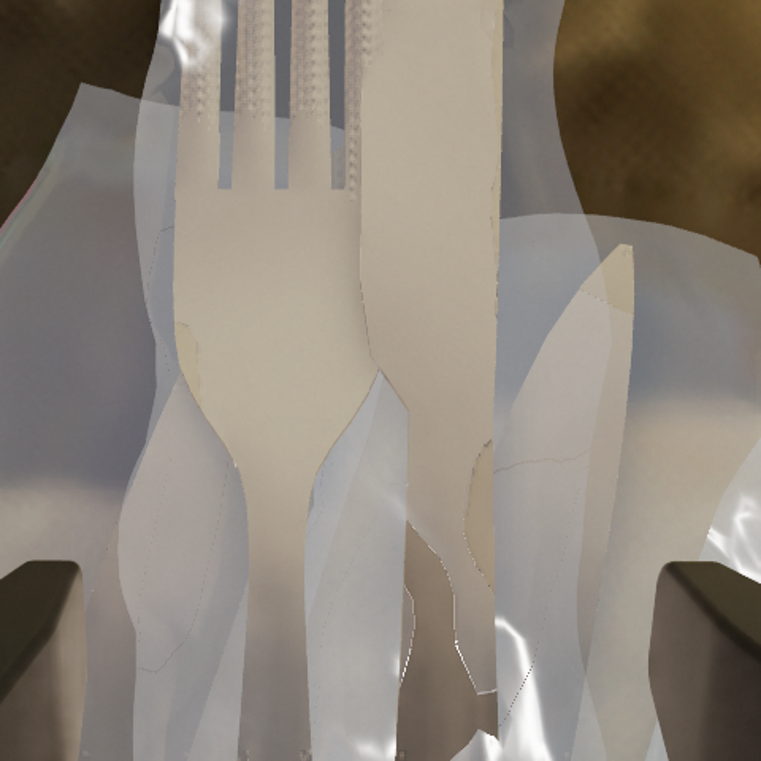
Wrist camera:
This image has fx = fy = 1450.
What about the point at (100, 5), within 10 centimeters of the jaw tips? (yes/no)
Yes
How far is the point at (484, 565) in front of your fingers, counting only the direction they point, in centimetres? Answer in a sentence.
The along-axis distance from the fingertips to the point at (484, 565) works out to 2.4 centimeters.
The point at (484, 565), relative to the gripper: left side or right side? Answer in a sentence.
The point at (484, 565) is positioned to the gripper's right.
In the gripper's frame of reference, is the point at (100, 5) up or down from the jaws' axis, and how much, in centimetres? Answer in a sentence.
The gripper's vertical error to the point at (100, 5), expressed in its own frame, is 3.9 centimeters up.
